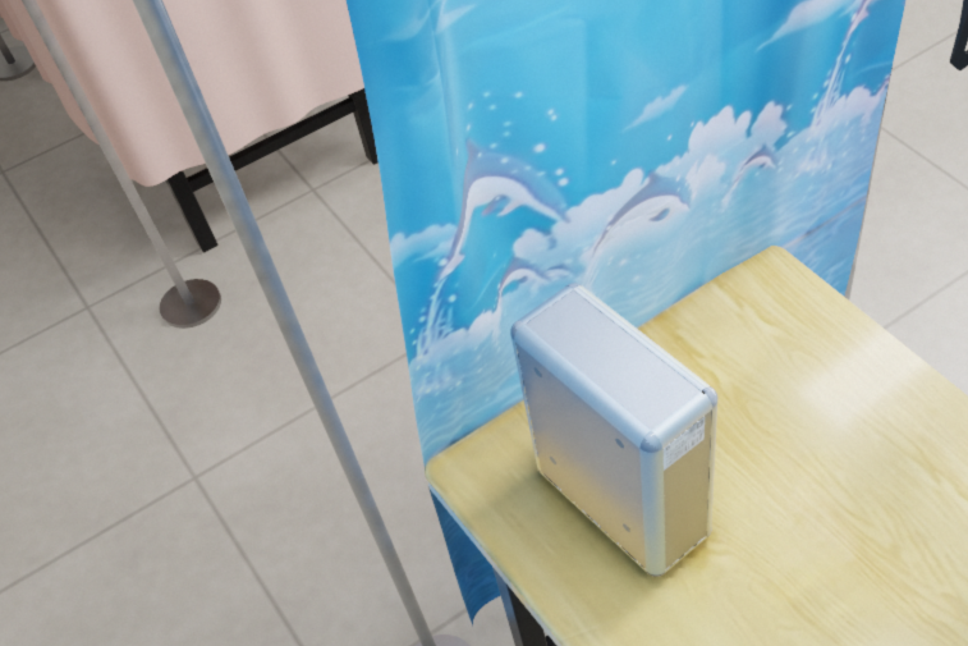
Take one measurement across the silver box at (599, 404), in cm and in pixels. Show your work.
True size ≈ 30.6 cm
Endpoints: (512, 323), (712, 510)
Size in pixels = sqrt((712 - 512)^2 + (510 - 323)^2) = 274 px
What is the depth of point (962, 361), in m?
2.353
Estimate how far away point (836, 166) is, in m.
1.547
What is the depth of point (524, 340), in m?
1.147
